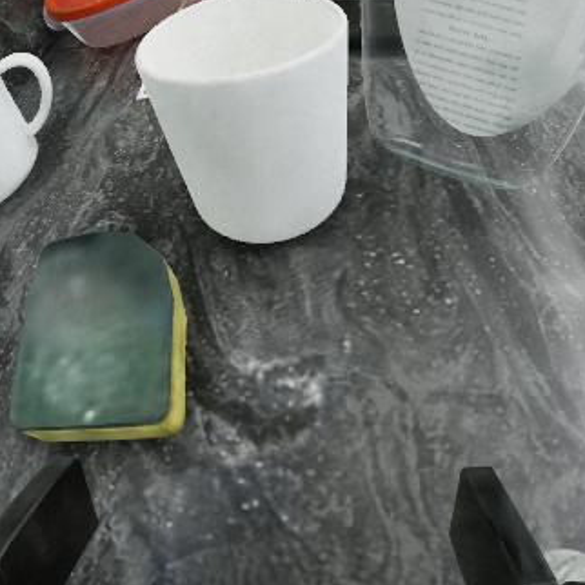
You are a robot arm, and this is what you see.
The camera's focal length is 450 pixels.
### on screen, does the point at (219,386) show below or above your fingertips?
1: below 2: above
2

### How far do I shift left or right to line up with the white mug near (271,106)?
left: 4mm

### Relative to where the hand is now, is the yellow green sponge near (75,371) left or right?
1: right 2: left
2

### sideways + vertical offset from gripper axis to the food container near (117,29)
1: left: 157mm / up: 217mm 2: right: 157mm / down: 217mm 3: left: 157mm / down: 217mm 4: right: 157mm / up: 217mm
1

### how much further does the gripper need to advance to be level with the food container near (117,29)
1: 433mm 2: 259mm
2

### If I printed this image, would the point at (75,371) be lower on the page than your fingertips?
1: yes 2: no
2

